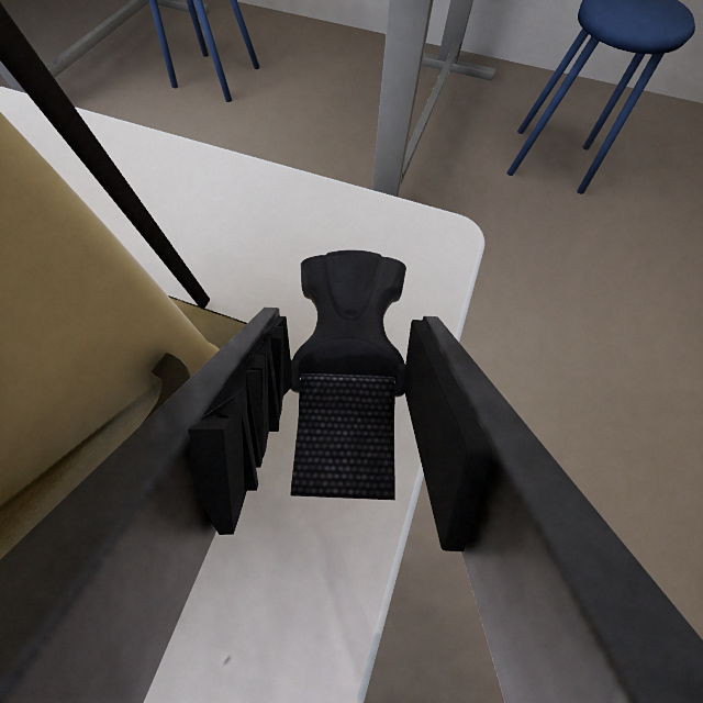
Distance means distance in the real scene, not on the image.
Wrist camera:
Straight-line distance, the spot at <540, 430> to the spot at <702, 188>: 1.258 m.
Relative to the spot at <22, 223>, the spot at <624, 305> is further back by 0.991 m.
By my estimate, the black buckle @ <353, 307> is 0.092 m from the camera.
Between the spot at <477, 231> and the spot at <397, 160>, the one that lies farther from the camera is the spot at <397, 160>.
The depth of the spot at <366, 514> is 0.169 m.
